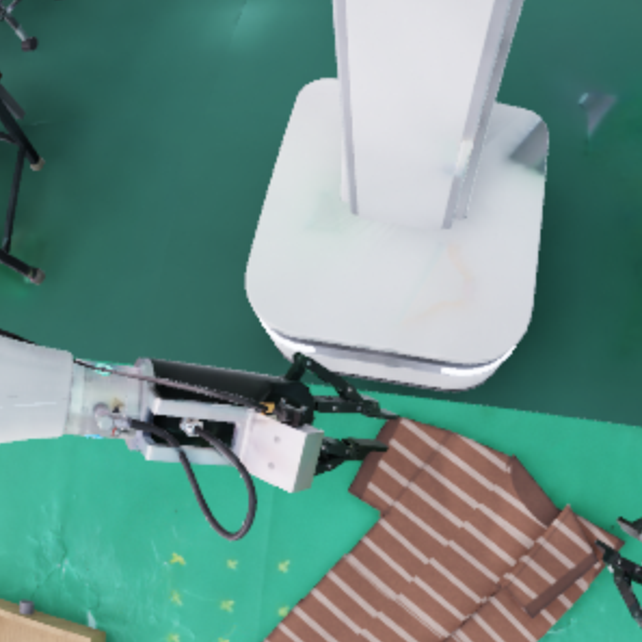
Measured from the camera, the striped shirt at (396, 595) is 56 cm away.
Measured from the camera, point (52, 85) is 173 cm away.
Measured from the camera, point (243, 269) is 144 cm away.
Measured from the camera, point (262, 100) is 159 cm away.
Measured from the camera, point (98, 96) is 168 cm away.
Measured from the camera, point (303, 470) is 40 cm away.
